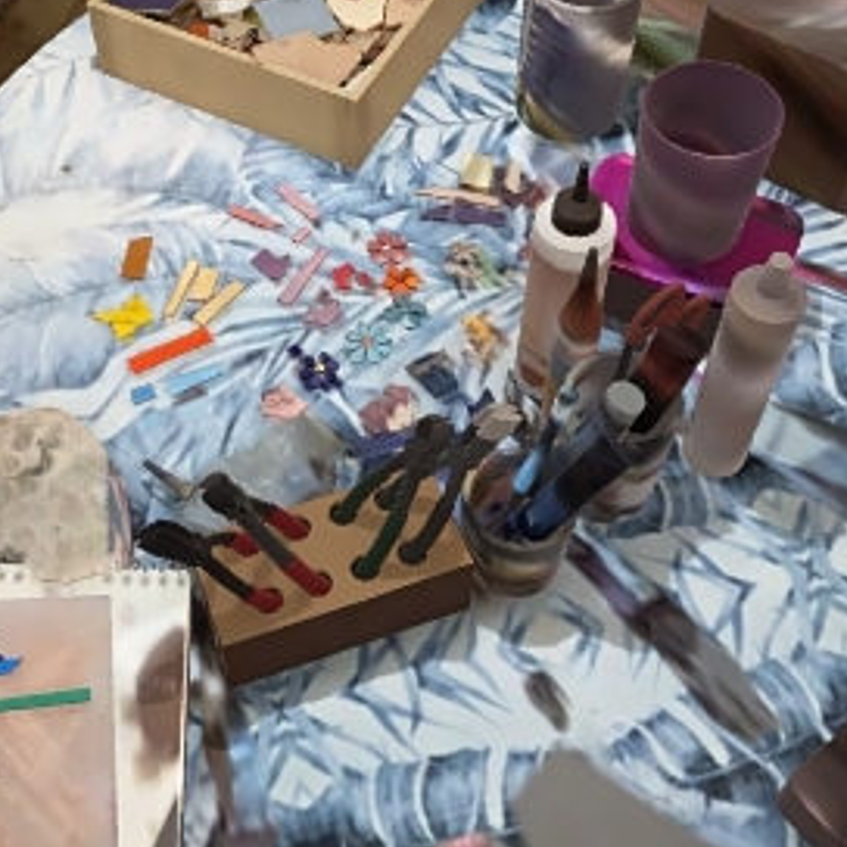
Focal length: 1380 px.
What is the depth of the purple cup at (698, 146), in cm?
101.8
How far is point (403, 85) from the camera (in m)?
1.272
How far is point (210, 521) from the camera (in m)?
1.031
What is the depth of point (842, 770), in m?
0.869
